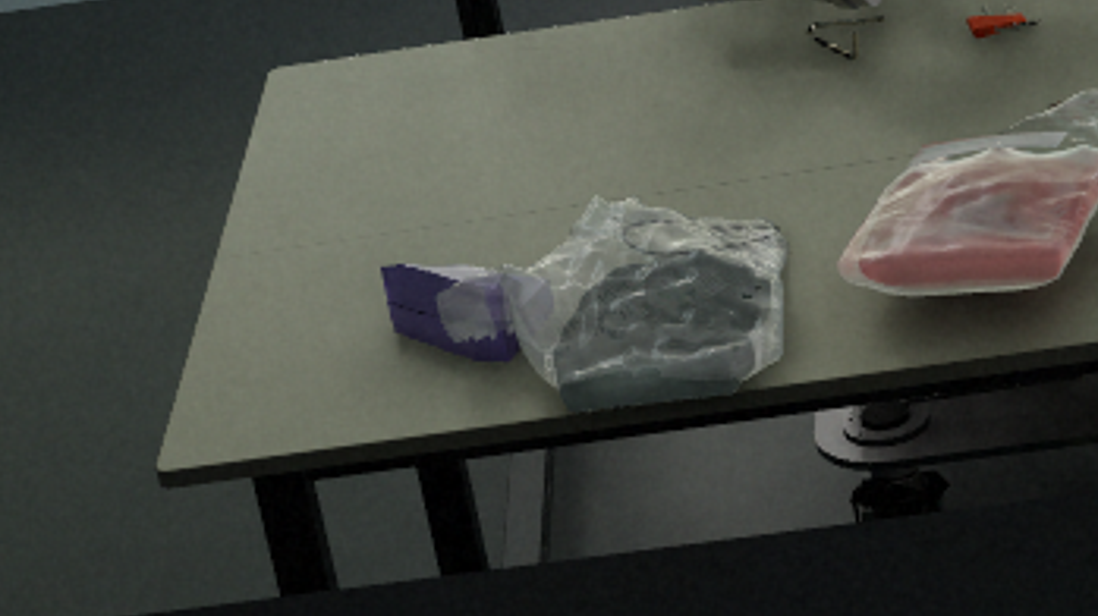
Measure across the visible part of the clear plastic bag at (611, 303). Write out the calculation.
True size ≈ 28.1 cm
Edges: (438, 303), (783, 303)
Apparent size = 783 - 438 = 345 px
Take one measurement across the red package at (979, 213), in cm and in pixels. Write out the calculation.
True size ≈ 19.8 cm
Edges: (862, 221), (1097, 206)
Apparent size = sqrt((1097 - 862)^2 + (221 - 206)^2) = 235 px
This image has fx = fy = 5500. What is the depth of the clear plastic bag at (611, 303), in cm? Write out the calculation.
Depth = focal length * true size / apparent size = 5500 * 28.1 / 345 = 448.0 cm
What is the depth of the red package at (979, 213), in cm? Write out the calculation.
Depth = focal length * true size / apparent size = 5500 * 19.8 / 235 = 463.4 cm
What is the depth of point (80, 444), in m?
6.284
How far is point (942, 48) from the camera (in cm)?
495.7
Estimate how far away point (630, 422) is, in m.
4.425
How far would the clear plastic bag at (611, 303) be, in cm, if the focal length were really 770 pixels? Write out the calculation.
Depth = focal length * true size / apparent size = 770 * 28.1 / 345 = 62.7 cm
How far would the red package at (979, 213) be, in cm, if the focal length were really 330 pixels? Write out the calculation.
Depth = focal length * true size / apparent size = 330 * 19.8 / 235 = 27.8 cm
